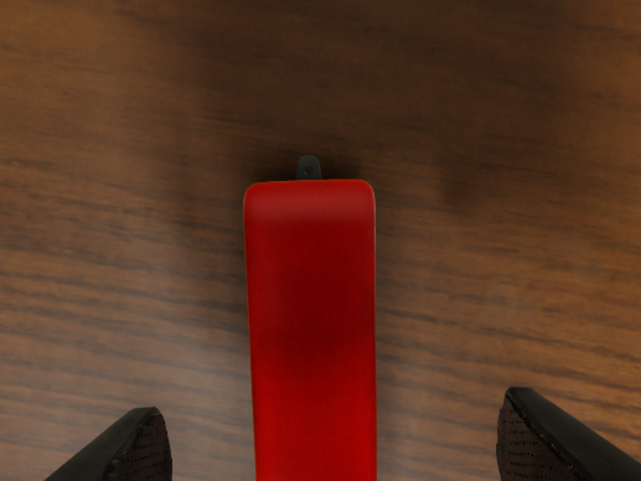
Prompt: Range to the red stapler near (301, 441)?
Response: About 0.098 meters

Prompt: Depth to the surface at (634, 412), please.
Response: About 0.136 meters

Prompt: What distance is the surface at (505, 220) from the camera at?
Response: About 0.128 meters

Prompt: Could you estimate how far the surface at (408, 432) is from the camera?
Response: About 0.136 meters

